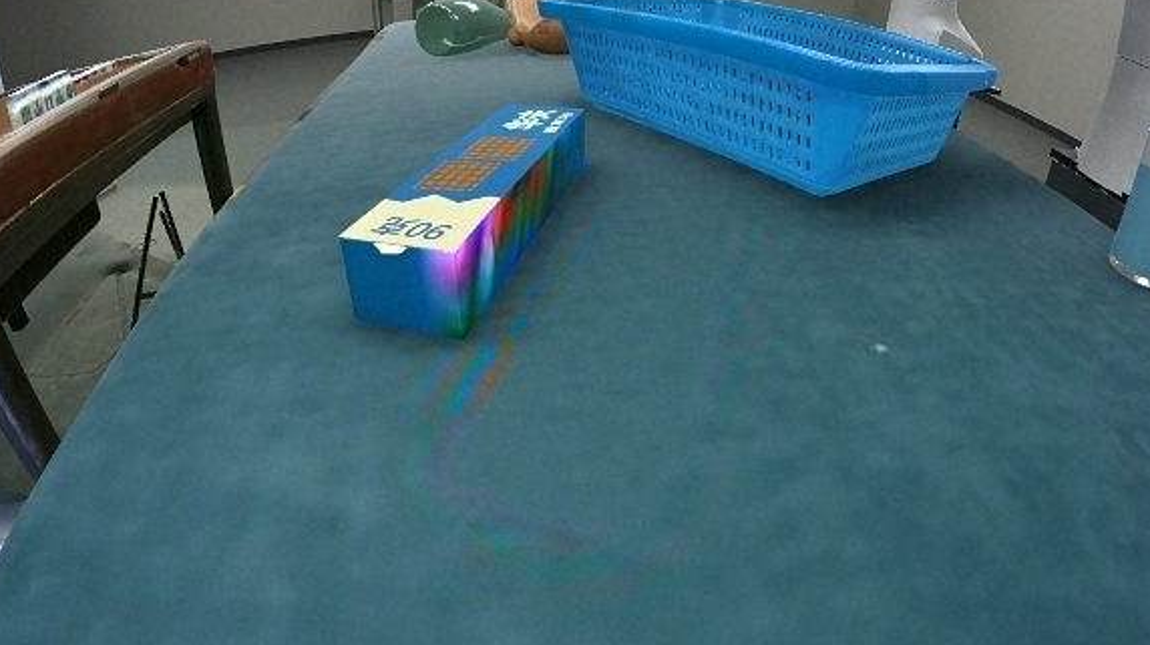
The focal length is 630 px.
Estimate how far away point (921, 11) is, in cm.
80.9
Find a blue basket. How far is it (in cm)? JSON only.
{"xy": [855, 99], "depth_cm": 32.9}
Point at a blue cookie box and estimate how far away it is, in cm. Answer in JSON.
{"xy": [411, 278], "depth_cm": 24.9}
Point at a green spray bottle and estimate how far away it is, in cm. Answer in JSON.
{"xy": [471, 33], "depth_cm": 76.2}
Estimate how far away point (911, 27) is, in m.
0.832
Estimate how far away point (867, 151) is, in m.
0.375
